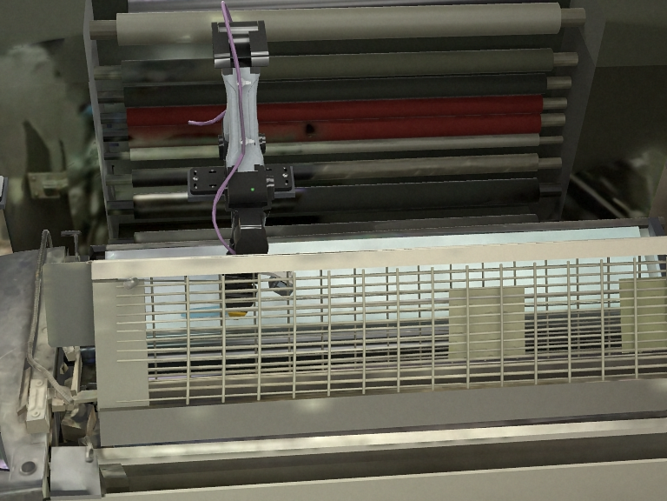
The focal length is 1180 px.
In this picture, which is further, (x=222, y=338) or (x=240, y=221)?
(x=240, y=221)

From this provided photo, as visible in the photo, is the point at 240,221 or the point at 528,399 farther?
the point at 240,221

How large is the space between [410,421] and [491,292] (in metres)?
0.243

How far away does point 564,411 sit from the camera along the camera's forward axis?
1.873m

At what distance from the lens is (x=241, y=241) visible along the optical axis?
2.000m

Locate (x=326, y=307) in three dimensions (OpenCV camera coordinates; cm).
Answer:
(-1.0, 9.2, 190.6)

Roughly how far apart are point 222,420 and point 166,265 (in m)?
0.253

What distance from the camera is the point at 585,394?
1.877 metres

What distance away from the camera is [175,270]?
1828 mm

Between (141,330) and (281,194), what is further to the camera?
(281,194)

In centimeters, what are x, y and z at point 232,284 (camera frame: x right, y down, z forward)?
(-17.9, 6.1, 209.4)

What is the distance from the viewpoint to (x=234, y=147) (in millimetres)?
2012

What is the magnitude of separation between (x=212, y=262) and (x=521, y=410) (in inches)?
21.21

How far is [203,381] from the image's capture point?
6.001 feet

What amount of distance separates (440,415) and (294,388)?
0.763ft

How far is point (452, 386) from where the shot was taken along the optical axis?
1869 millimetres

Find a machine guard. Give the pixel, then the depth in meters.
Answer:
(125, 412), 1.802 meters

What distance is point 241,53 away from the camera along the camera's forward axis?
6.634ft
